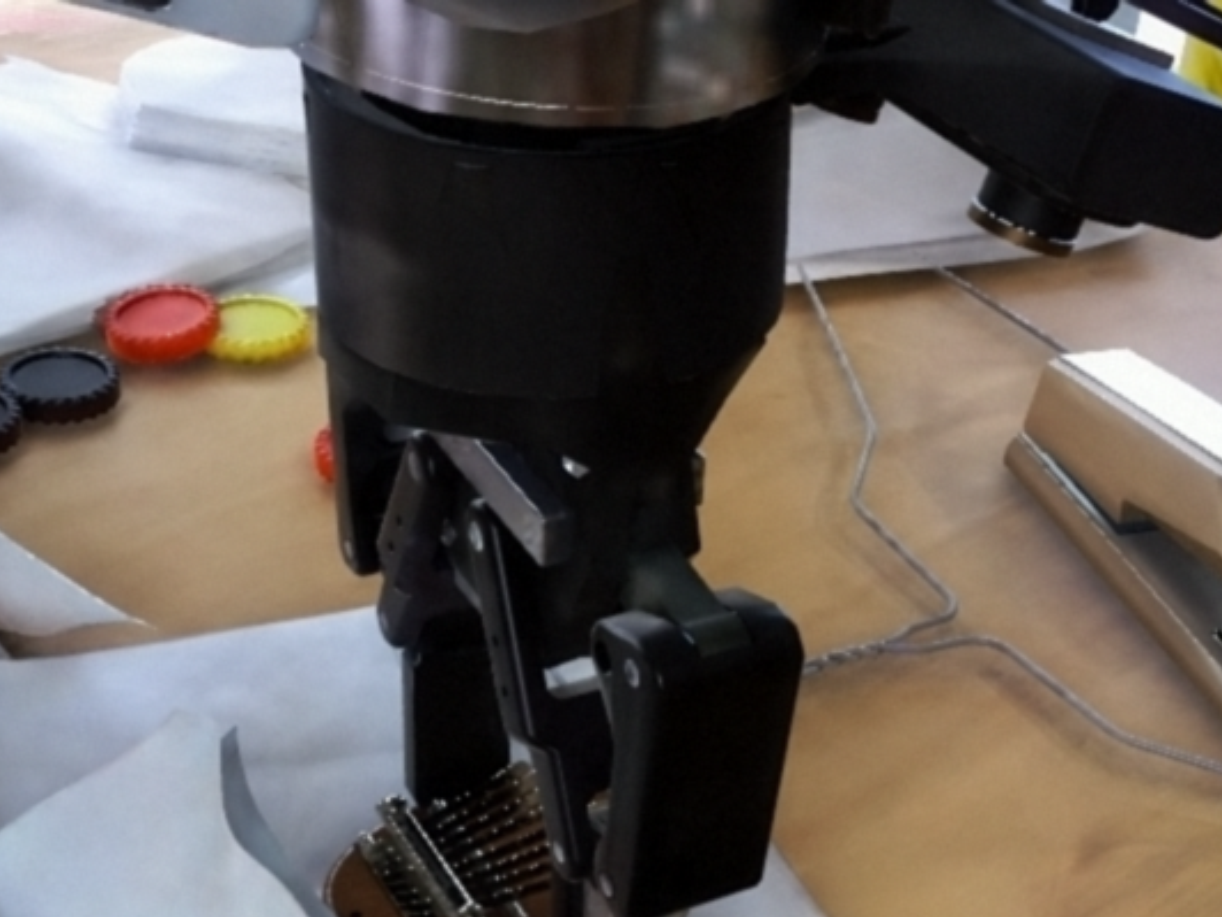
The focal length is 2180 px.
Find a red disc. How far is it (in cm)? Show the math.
Position in the image: (187, 327)
Edges: (105, 334), (220, 315)
Size in the image = √((220 − 105)² + (334 − 315)²) = 117 px
True size ≈ 3.2 cm
Distance = focal length × true size / size in the image = 2180 × 3.2 / 117 = 59.6 cm
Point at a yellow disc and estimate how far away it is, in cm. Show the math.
Position in the image: (272, 318)
Edges: (221, 329), (309, 329)
Size in the image = 309 − 221 = 88 px
True size ≈ 2.5 cm
Distance = focal length × true size / size in the image = 2180 × 2.5 / 88 = 61.9 cm
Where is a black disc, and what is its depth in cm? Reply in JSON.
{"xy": [40, 394], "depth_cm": 59.2}
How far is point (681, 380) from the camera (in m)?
0.341
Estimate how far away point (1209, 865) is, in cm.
49.8
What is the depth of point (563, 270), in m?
0.321
